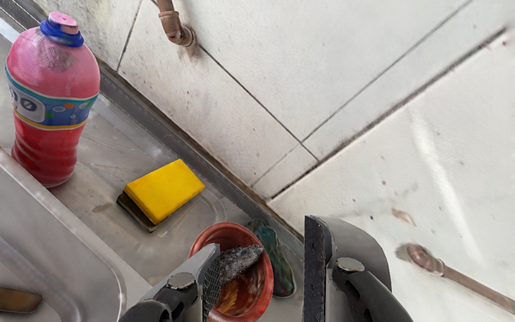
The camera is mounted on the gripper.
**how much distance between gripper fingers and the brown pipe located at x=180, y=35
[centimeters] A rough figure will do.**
Around 34 cm.

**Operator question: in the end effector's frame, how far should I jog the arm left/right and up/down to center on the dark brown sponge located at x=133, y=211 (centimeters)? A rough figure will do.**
19 cm to the left, 4 cm down.

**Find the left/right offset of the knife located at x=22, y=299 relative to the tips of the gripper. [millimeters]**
236 mm to the left.

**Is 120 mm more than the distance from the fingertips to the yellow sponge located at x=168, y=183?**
No.

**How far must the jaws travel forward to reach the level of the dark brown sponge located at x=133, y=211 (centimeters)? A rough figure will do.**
Around 20 cm.

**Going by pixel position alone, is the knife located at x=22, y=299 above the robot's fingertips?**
No.

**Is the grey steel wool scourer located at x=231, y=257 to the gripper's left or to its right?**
Left.

